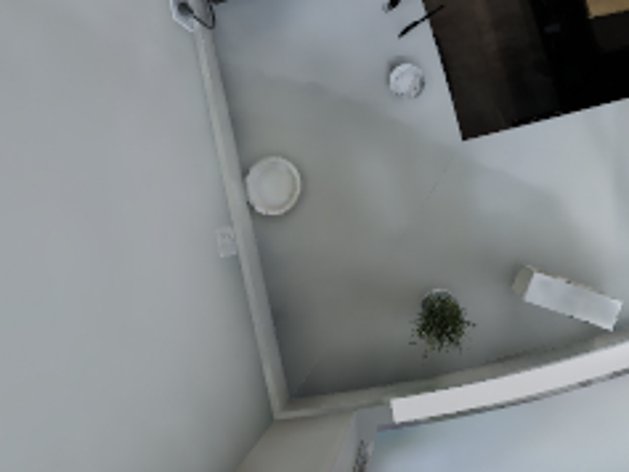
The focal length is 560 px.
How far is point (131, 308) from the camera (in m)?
0.864
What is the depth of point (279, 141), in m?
1.508
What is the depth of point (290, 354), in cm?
144.8
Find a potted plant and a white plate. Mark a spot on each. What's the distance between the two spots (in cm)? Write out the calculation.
Potted plant: at (444, 319), depth ≈ 114.4 cm
White plate: at (277, 178), depth ≈ 150.0 cm
Difference across the image ≈ 46.4 cm
Depth difference = 150.0 − 114.4 = 35.6 cm
Distance = √(difference across the image² + depth difference²) = √(46.4² + 35.6²) = 58.5 cm
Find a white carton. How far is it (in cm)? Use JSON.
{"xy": [553, 298], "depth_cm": 110.0}
